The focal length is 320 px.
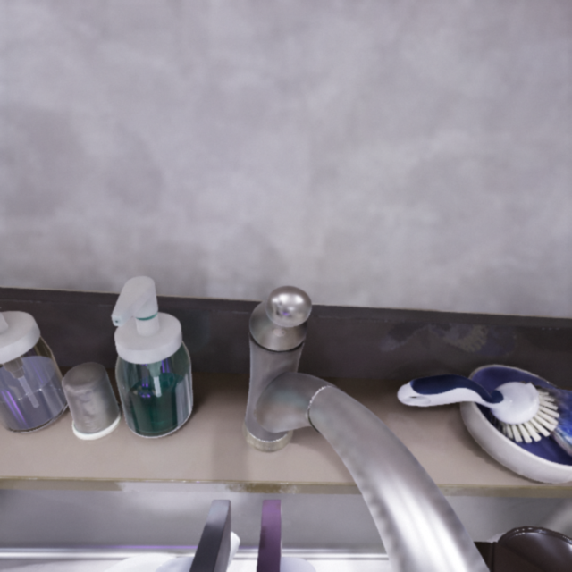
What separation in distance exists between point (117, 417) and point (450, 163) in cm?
42.4

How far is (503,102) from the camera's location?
0.273 metres

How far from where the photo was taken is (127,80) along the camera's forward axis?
0.258 metres

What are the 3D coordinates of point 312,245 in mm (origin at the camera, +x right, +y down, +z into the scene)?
(28, -43, 343)

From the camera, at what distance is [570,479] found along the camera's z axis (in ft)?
1.037

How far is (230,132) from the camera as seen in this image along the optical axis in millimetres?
281

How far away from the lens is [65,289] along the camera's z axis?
0.365 metres

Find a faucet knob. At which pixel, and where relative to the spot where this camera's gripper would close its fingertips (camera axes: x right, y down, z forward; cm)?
[278,312], offset (1.1, -8.0, 4.7)

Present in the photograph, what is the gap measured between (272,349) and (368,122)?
21.2 centimetres

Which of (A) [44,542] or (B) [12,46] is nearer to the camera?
(B) [12,46]

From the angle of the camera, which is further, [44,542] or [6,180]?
[44,542]

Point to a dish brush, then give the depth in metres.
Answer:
[443,390], 0.352 metres

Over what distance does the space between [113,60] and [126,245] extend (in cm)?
16.2

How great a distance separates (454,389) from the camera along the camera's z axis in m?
0.350

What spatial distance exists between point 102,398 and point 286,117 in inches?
12.50

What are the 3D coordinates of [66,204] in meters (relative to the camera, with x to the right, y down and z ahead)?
(-0.213, -0.079, 0.312)

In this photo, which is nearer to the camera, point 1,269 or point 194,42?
point 194,42

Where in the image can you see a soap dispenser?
(164, 404)

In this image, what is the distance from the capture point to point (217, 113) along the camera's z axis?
27.2 centimetres

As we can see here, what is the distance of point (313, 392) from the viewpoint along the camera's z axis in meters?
0.206
